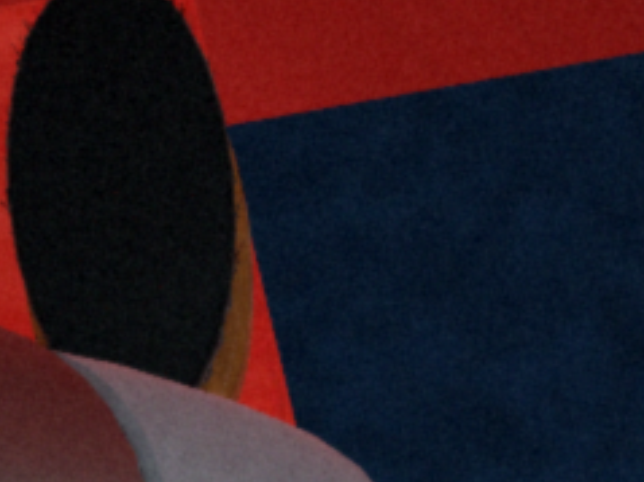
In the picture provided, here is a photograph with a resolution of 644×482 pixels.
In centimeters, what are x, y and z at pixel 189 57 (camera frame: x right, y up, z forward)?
(-3.8, 5.3, 120.5)

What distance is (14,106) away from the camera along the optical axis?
1.204 metres

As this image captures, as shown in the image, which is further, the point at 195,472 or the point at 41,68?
the point at 41,68

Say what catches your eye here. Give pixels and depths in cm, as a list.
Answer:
- wooden brush [146, 205]: 119.0 cm

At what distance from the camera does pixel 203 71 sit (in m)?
1.204

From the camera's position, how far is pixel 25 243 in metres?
1.188

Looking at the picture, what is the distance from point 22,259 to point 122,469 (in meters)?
0.582

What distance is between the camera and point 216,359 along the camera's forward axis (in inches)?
47.59

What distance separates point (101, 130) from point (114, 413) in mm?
581

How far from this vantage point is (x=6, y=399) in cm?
60.6

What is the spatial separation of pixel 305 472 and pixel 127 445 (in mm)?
39

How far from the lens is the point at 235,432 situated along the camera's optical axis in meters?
0.638

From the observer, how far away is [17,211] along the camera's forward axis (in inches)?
46.93

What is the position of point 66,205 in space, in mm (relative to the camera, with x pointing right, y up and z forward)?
(-73, 10, 1191)

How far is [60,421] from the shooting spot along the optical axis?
60.8cm

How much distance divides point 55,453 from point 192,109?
0.601m

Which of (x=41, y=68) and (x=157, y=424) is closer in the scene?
(x=157, y=424)
